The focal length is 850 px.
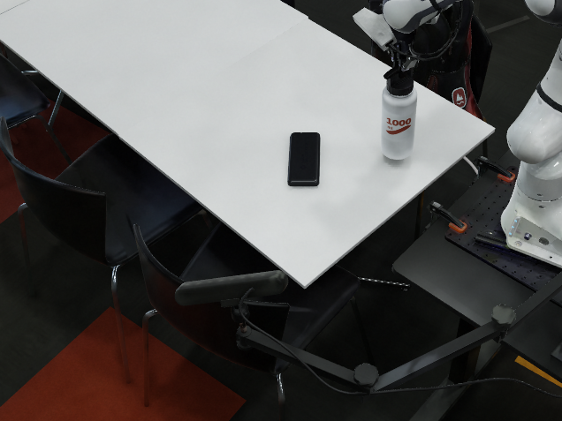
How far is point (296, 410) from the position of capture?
2.635 m

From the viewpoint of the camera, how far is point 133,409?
2670mm

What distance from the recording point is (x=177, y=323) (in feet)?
7.297

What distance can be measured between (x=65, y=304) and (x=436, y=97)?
1.447 metres

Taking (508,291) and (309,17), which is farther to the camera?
(309,17)

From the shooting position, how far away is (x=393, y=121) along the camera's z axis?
216.5 cm

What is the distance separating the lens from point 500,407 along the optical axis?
260.3 centimetres

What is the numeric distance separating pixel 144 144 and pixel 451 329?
1180 mm

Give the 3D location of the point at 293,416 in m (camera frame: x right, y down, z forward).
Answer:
(0.040, 0.635, 2.624)

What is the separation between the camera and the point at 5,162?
3426mm

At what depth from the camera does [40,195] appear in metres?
2.332

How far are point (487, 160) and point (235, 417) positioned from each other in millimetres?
1133

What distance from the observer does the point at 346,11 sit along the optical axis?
3993 mm

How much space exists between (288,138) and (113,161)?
25.61 inches

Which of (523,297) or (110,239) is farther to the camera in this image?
(110,239)

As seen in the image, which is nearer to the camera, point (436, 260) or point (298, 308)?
point (436, 260)

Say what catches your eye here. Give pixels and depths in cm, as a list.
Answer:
- black rectangular slab (302, 163): 230.1 cm
- white water bottle (395, 146): 223.1 cm

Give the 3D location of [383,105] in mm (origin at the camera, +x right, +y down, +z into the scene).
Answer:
(262, -270, 2162)
